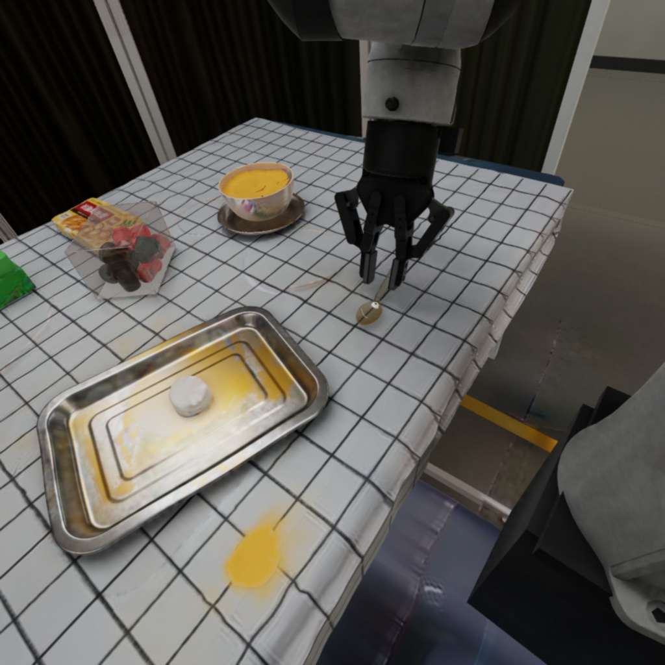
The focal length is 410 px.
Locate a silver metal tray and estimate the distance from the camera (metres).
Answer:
(250, 363), 0.445 metres

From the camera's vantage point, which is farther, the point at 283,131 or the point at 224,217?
the point at 283,131

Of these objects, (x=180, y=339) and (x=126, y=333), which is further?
(x=126, y=333)

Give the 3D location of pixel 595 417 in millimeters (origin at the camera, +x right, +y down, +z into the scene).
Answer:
(228, 73, 352)

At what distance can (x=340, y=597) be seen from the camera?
0.966ft

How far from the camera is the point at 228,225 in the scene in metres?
0.638

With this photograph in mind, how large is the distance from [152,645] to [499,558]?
12.31 inches

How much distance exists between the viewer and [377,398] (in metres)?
0.404

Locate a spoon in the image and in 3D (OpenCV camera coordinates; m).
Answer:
(365, 310), at (0.040, -0.026, 0.487)

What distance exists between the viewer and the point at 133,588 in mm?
307

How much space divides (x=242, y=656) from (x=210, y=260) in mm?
466

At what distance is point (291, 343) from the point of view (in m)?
0.440

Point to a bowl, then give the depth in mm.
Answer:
(266, 204), 591 mm

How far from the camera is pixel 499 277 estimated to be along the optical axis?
0.509m

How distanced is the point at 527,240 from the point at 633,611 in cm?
43.2

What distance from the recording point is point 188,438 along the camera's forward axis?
388 mm

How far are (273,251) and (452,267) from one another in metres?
0.252

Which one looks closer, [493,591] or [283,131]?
[493,591]

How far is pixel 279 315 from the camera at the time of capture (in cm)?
49.6

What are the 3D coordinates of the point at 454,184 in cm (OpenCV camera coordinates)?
(20.3, -24.7, 67.6)

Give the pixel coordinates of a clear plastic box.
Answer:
[126, 248]
